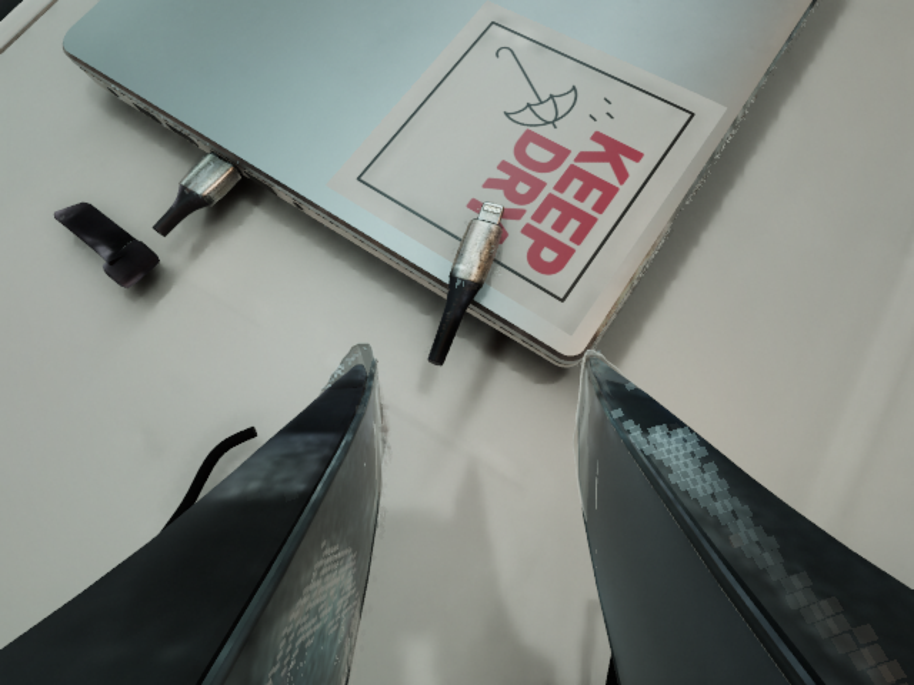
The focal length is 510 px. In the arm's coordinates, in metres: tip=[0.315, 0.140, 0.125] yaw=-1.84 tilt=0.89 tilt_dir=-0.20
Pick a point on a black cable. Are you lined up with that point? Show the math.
Black cable: at (234, 438)
Spot straight below the gripper: (489, 446)
Gap right in the image ≈ -0.073 m
Gap up in the image ≈ 0.001 m
Image right, in the arm's axes = (cos(yaw), sin(yaw)) = (cos(-1.84), sin(-1.84)) = (-0.266, -0.964)
Image up, in the arm's axes = (-sin(yaw), cos(yaw)) = (0.964, -0.266)
Move = gap right × image right + gap up × image up = -0.073 × (-0.266, -0.964) + 0.001 × (0.964, -0.266) = (0.020, 0.070) m
New position = tip + move = (0.315, 0.140) + (0.020, 0.070) = (0.335, 0.210) m
Length of the move = √(0.020² + 0.070²) = 0.073 m
Lined up (within 0.02 m)? 0.073 ≥ 0.02, so no
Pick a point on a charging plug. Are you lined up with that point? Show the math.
Charging plug: at (480, 231)
Spot straight below the gripper: (489, 446)
Gap right in the image ≈ -0.001 m
Gap up in the image ≈ 0.057 m
Image right, in the arm's axes = (cos(yaw), sin(yaw)) = (cos(-1.84), sin(-1.84)) = (-0.266, -0.964)
Image up, in the arm's axes = (-sin(yaw), cos(yaw)) = (0.964, -0.266)
Move = gap right × image right + gap up × image up = -0.001 × (-0.266, -0.964) + 0.057 × (0.964, -0.266) = (0.055, -0.014) m
New position = tip + move = (0.315, 0.140) + (0.055, -0.014) = (0.370, 0.126) m
Length of the move = √(0.055² + (-0.014)²) = 0.057 m
Lined up (within 0.02 m)? 0.057 ≥ 0.02, so no
